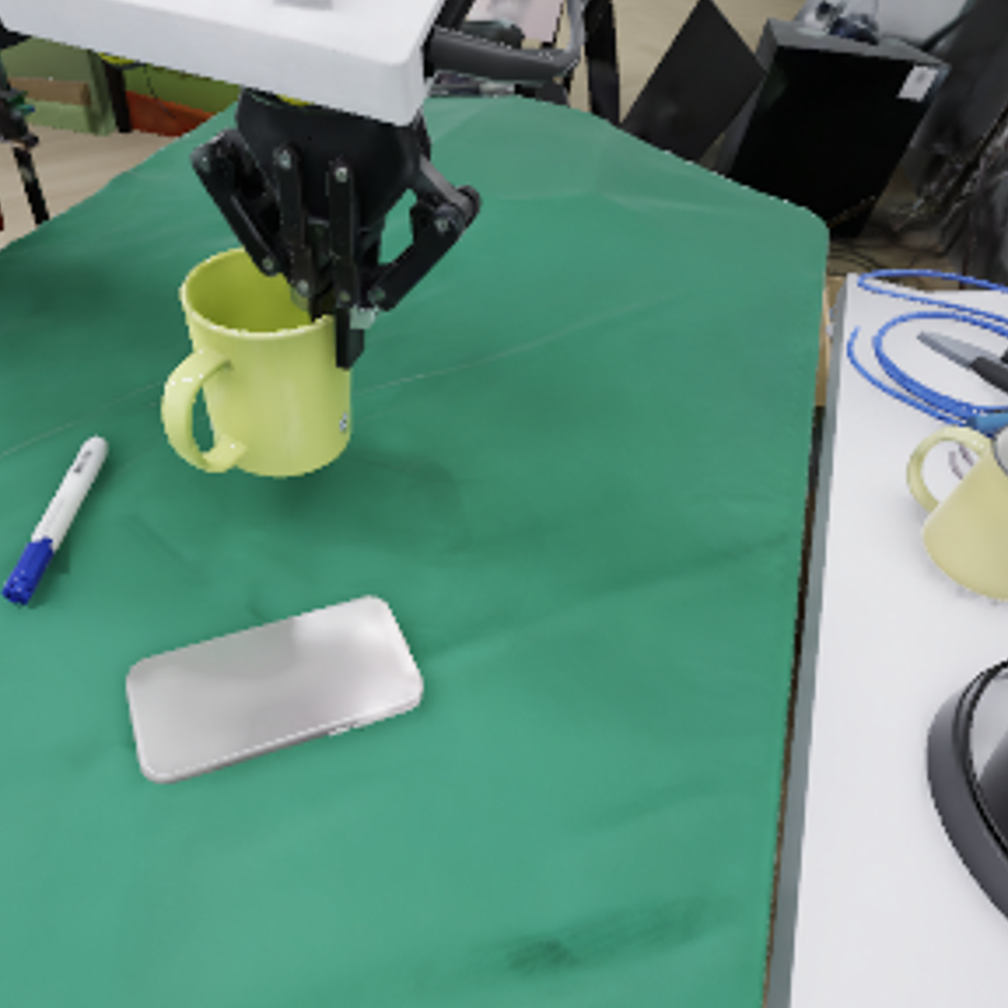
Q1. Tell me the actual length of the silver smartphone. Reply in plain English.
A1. Measured end to end, the silver smartphone is approximately 147 mm.

